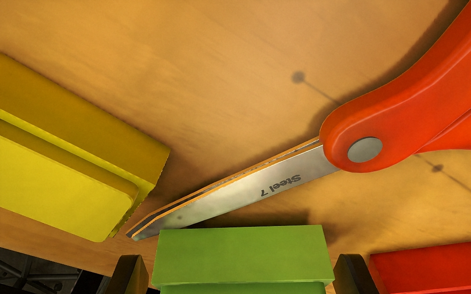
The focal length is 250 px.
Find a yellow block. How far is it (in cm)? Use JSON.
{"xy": [98, 158], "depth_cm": 6.5}
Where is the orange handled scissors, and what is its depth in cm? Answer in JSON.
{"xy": [393, 110], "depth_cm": 6.5}
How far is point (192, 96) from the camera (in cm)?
7.6
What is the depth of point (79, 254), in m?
0.125
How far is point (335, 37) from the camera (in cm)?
6.6
